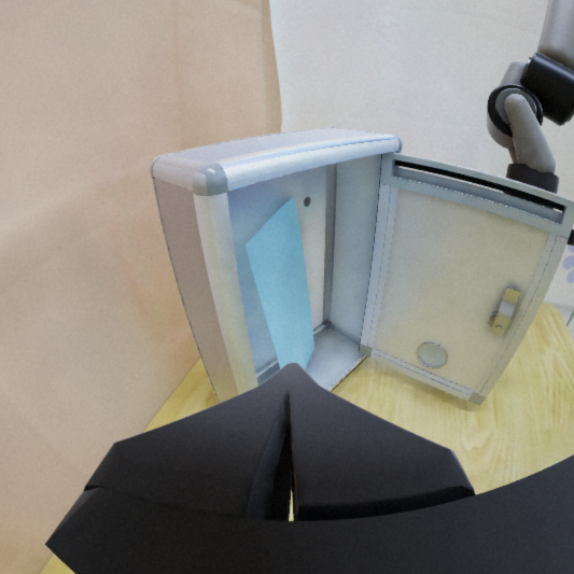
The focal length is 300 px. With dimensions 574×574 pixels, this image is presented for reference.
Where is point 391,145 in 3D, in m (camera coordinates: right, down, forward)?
(0.085, -0.115, 0.215)

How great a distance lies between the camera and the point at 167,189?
0.161 m

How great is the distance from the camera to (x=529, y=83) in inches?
6.40

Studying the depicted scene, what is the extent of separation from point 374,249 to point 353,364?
0.500 ft

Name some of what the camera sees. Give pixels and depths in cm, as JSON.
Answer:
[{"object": "light blue sheet", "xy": [275, 274], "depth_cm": 24.7}]

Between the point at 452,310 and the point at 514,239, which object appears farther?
the point at 452,310

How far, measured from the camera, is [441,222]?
0.735 feet

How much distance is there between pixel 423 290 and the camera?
26.7 centimetres

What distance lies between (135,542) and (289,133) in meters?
0.263

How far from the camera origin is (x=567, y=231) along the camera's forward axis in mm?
150

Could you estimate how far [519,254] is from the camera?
188 millimetres

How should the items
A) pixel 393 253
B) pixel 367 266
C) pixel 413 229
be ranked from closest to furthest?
1. pixel 413 229
2. pixel 393 253
3. pixel 367 266

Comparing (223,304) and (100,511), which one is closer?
(100,511)

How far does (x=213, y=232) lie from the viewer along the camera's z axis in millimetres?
140

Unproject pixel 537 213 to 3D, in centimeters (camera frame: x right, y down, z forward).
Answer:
(19.2, -5.3, 16.5)

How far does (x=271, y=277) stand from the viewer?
0.241 metres

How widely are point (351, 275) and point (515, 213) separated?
0.669 feet

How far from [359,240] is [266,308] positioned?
144 mm
